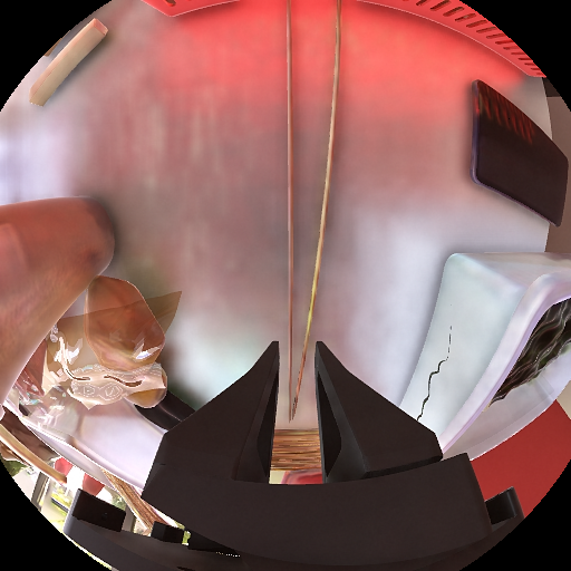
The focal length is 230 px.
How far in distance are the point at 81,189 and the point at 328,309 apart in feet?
0.643

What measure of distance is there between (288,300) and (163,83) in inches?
6.31

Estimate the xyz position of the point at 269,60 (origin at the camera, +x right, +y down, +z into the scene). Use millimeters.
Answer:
(-9, -122, 82)

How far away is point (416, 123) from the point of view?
0.097m

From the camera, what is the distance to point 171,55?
74mm

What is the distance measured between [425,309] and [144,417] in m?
0.319

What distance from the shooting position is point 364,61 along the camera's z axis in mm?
81

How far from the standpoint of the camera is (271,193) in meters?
0.118

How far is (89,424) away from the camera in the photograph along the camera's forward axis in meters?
0.134

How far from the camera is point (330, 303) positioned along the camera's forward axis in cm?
15.0

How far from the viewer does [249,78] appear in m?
0.087

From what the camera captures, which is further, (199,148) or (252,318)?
(252,318)

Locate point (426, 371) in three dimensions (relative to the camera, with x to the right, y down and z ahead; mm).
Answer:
(115, 71, 155)

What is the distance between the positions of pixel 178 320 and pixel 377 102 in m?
0.192

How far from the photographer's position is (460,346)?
0.111 m

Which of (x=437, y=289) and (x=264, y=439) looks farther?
(x=437, y=289)

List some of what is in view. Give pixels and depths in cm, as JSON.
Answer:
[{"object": "wooden skewer", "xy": [290, 115], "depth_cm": 9.6}, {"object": "white plastic bin", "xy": [522, 286], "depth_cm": 6.8}, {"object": "small plastic bag", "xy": [124, 363], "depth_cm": 9.7}, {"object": "black rectangular slab", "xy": [510, 161], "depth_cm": 9.3}]

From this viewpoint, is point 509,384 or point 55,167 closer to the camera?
point 55,167
